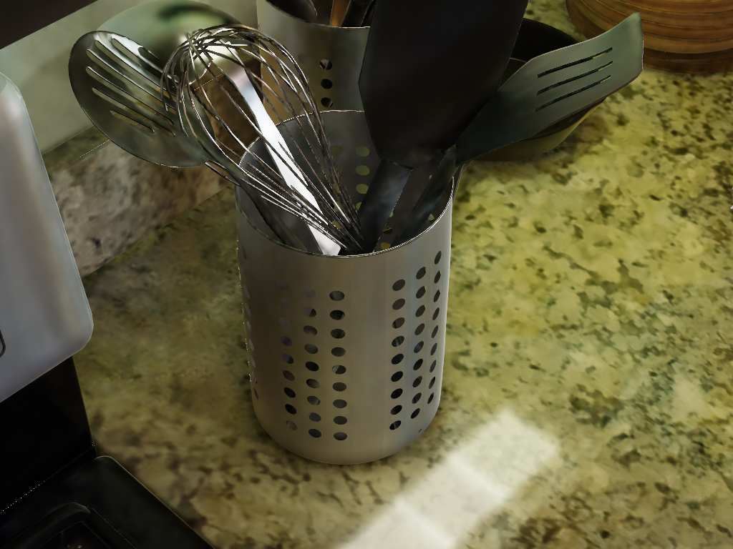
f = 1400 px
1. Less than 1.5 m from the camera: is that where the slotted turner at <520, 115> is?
yep
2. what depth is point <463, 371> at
The depth is 0.897 m.
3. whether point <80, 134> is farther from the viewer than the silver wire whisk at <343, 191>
yep
